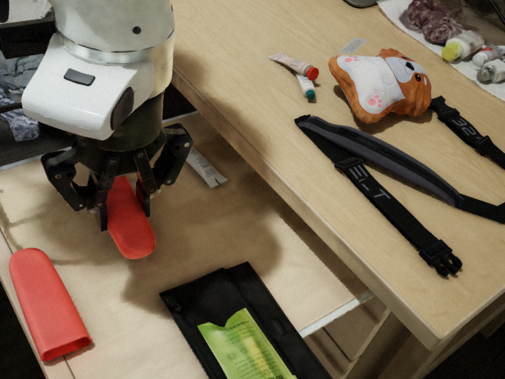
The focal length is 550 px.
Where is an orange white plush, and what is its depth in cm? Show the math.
Pixel: (381, 81)
Opposite edges: (343, 91), (428, 78)
Apparent size = sqrt((428 - 343)^2 + (91 - 78)^2) = 86 px
Actual size: about 11.0 cm
Distance = focal length * actual size / apparent size = 550 * 11.0 / 86 = 70.3 cm
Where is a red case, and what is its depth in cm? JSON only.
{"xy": [63, 334], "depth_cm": 48.0}
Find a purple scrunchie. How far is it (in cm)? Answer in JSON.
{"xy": [431, 24], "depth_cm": 84.9}
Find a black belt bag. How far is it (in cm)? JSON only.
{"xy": [335, 137], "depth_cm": 63.4}
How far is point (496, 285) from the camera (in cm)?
53.9
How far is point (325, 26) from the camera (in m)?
0.833
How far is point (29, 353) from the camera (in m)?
1.190
